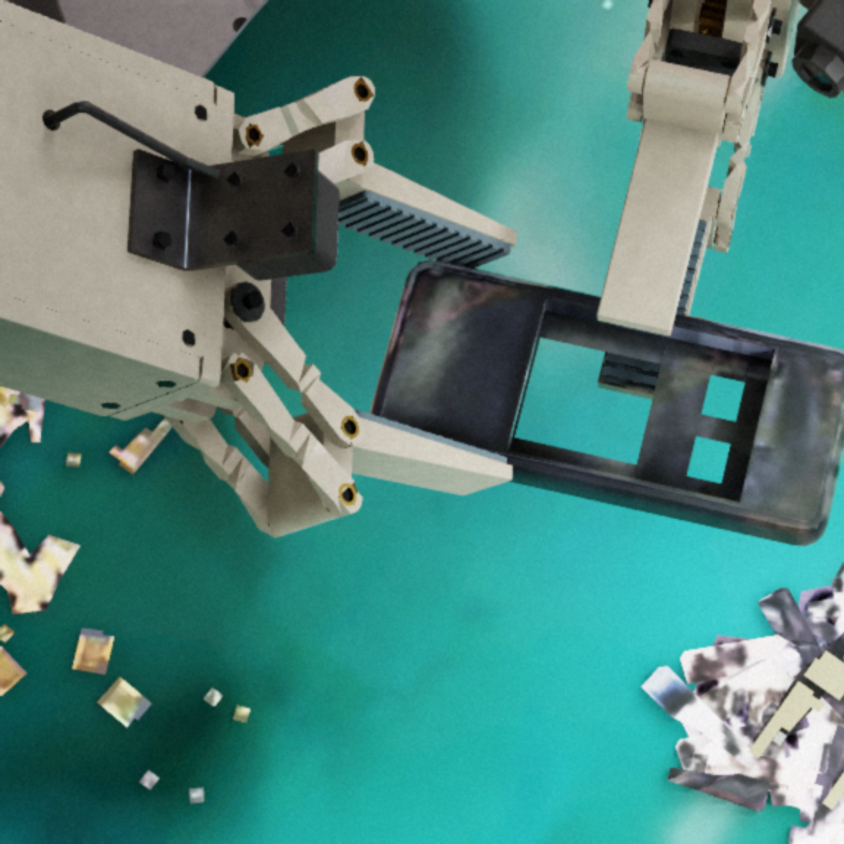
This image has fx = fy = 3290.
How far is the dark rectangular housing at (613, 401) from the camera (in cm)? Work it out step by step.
True span ≈ 12.9 cm
Endpoints: (387, 351), (843, 452)
Span in pixels = sqrt((843 - 387)^2 + (452 - 351)^2) = 467 px
Distance from the camera = focal length * true span / span in pixels = 3290 * 12.9 / 467 = 90.9 cm
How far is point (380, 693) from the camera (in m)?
1.083
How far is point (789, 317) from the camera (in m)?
1.124
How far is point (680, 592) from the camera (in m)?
1.093
